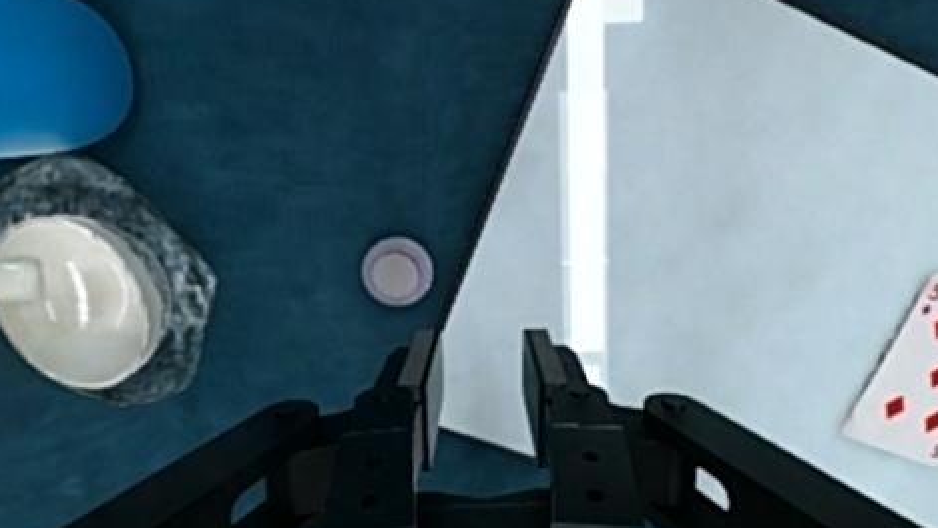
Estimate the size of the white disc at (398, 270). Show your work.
True size: about 3.0 cm
Endpoints: (362, 270), (432, 270)
Size in pixels = 432 - 362 = 70 px
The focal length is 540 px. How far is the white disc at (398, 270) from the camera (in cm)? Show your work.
Distance from the camera = focal length * true size / size in pixels = 540 * 3.0 / 70 = 23.1 cm
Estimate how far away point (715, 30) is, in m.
0.21
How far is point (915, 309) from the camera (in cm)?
24.5
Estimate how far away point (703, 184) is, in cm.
23.0
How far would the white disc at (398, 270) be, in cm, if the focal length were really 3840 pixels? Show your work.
Distance from the camera = focal length * true size / size in pixels = 3840 * 3.0 / 70 = 164.6 cm
